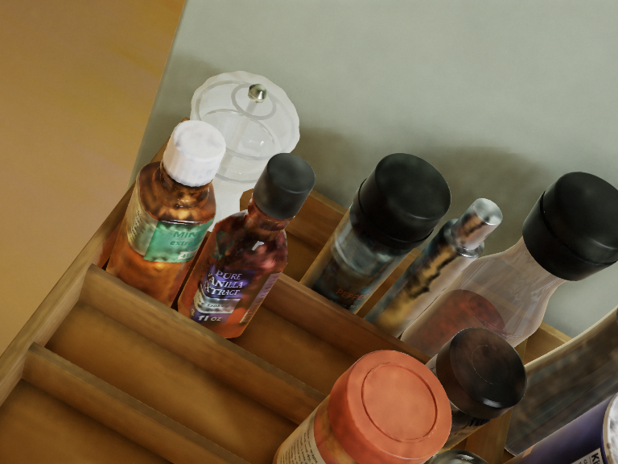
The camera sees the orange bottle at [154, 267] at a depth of 43.4 centimeters.
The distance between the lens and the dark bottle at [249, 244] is 41.2 centimeters.
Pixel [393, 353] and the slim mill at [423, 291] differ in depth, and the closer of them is pixel [393, 353].
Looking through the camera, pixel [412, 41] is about 44.0 centimeters away.
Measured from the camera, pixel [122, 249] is 43.7 centimeters away.
